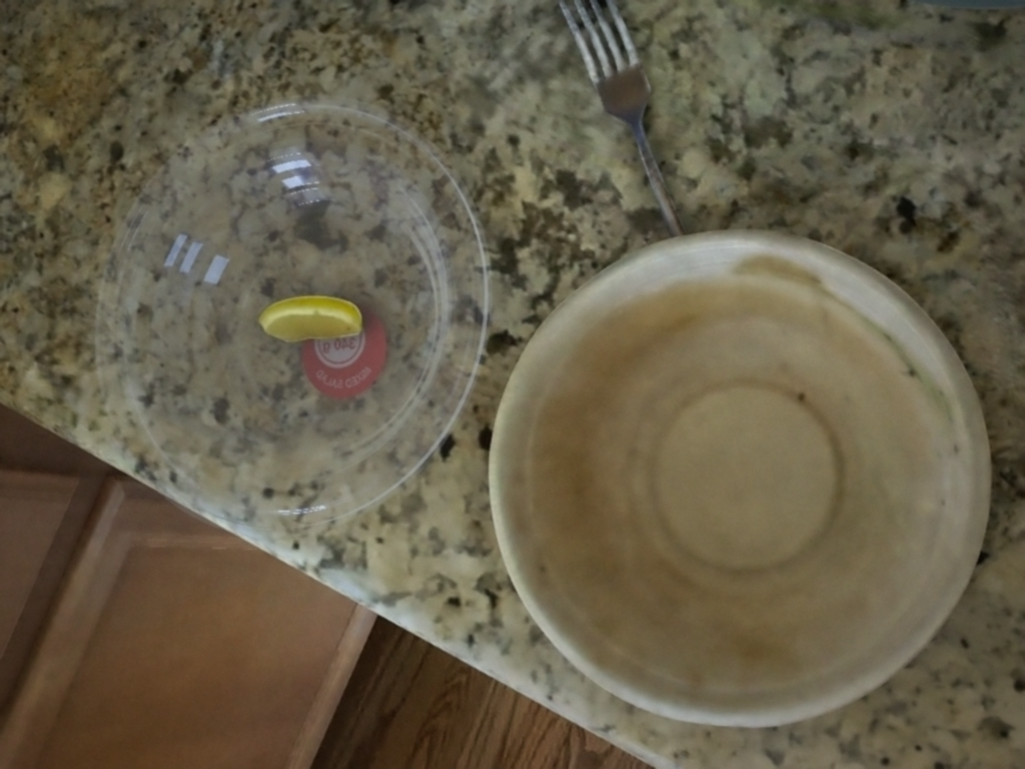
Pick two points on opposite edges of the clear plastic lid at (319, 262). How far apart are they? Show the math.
True size ≈ 22.7 cm
Edges: (193, 516), (394, 114)
Apparent size = √((394 − 193)² + (516 − 114)²) = 449 px
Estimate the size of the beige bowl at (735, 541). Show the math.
True size ≈ 20.6 cm
Edges: (542, 631), (937, 326)
Apparent size = √((937 − 542)² + (631 − 326)²) = 499 px
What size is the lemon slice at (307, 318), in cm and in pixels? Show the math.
True size ≈ 5.5 cm
Edges: (260, 323), (360, 313)
Apparent size = √((360 − 260)² + (323 − 313)²) = 100 px
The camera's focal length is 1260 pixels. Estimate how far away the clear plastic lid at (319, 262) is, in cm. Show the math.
Depth = focal length × true size / apparent size = 1260 × 22.7 / 449 = 63.7 cm
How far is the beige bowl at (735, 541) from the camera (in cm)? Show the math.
Depth = focal length × true size / apparent size = 1260 × 20.6 / 499 = 52.0 cm
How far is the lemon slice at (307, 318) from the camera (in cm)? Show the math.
Depth = focal length × true size / apparent size = 1260 × 5.5 / 100 = 69.3 cm
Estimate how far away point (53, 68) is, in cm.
75.7
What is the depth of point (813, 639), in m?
0.54
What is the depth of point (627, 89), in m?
0.63
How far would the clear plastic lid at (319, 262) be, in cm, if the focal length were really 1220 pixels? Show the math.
Depth = focal length × true size / apparent size = 1220 × 22.7 / 449 = 61.7 cm
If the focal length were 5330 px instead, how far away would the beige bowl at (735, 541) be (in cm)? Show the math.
Depth = focal length × true size / apparent size = 5330 × 20.6 / 499 = 220.0 cm
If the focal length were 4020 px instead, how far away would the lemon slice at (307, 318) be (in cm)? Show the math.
Depth = focal length × true size / apparent size = 4020 × 5.5 / 100 = 221.1 cm
